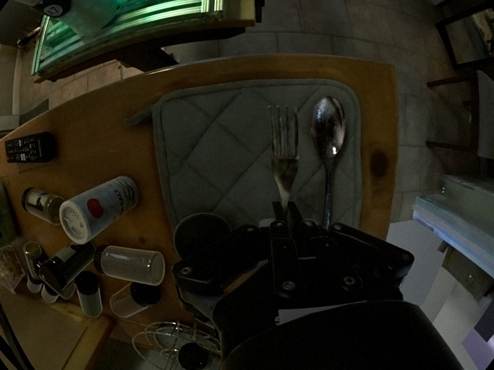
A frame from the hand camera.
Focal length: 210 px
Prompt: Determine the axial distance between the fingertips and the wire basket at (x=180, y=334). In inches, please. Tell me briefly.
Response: About 1.1 inches along the axis.

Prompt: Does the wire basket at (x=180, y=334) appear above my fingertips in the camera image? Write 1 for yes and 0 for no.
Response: 0.

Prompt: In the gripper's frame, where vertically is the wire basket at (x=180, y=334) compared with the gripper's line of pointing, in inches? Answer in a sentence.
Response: It's 9.9 inches down.

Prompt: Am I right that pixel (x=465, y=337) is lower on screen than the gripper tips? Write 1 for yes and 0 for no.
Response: 1.

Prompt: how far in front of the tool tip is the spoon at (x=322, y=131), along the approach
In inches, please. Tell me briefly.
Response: 1.4 inches forward.

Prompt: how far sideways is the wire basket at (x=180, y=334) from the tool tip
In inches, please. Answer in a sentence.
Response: It's 5.6 inches to the left.

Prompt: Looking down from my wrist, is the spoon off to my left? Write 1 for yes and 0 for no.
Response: 0

